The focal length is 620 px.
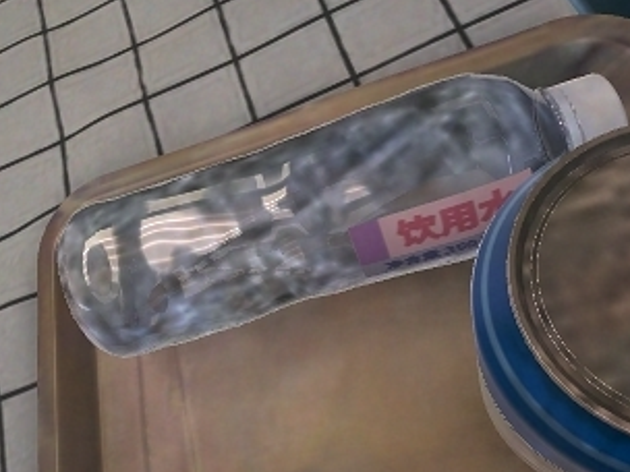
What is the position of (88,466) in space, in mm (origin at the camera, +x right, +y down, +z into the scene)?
(-82, 84, 221)

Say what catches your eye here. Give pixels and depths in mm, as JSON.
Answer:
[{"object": "bottle", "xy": [450, 133], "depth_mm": 175}]

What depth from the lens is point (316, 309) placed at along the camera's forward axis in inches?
8.84

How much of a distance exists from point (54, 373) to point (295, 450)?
0.314 feet

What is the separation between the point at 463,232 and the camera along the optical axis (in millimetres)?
181

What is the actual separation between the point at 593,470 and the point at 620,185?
0.05m

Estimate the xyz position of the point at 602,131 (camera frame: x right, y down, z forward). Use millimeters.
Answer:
(83, -30, 183)

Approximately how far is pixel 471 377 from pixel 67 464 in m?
0.14

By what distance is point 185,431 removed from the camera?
0.721ft

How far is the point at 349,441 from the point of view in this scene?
0.673 feet

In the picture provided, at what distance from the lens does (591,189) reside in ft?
0.34

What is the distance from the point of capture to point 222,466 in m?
0.21

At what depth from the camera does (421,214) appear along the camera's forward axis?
0.18 m

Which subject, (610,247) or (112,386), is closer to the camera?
(610,247)

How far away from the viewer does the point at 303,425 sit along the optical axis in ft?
0.69

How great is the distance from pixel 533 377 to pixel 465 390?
0.10m

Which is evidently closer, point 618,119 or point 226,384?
point 618,119

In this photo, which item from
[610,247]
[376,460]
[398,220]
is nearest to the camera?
[610,247]
